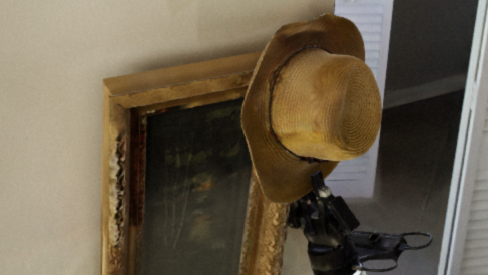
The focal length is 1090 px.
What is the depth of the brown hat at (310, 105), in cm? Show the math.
True size ≈ 21.3 cm
Edges: (242, 127), (376, 85)
Apparent size = √((376 - 242)² + (127 - 85)²) = 140 px
Distance from the camera = focal length · true size / apparent size = 1090 · 21.3 / 140 = 165.8 cm
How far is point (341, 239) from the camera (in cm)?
173.9
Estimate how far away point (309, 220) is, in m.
1.753
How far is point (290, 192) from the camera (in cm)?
169.9
